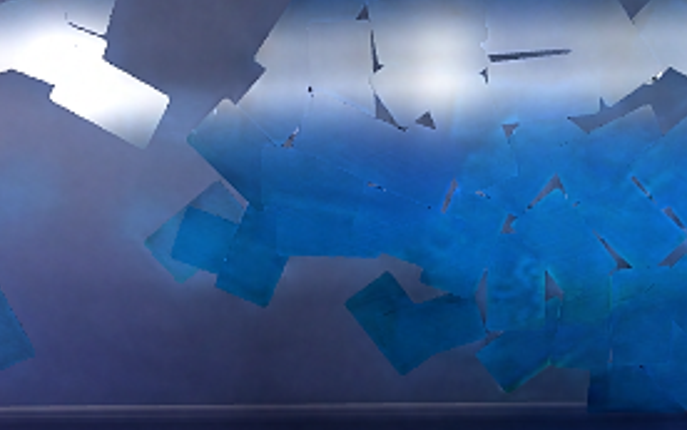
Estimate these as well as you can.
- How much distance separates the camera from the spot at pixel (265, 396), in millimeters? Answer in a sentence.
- In this image, the depth of the spot at pixel (265, 396) is roughly 124 millimeters.
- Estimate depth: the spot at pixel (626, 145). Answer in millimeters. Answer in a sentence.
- From the lens, the spot at pixel (626, 145) is about 115 millimeters away.
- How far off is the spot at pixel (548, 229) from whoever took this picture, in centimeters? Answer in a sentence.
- From the viewpoint of this photo, the spot at pixel (548, 229) is 11.7 centimeters away.
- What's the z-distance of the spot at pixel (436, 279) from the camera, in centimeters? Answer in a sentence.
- From where the picture was taken, the spot at pixel (436, 279) is about 11.8 centimeters away.
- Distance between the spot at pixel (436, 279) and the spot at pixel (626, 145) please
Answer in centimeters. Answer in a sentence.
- The distance of the spot at pixel (436, 279) from the spot at pixel (626, 145) is about 2.9 centimeters.
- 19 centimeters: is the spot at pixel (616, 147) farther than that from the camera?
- Nope
